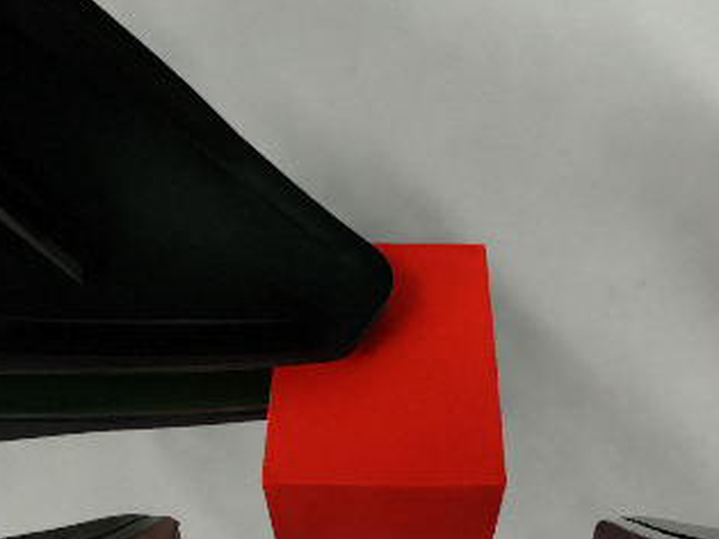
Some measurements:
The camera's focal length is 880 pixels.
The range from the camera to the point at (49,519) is 0.32 m.
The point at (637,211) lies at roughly 0.23 m from the camera.
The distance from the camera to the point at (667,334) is 0.23 m.
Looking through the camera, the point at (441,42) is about 0.25 m away.
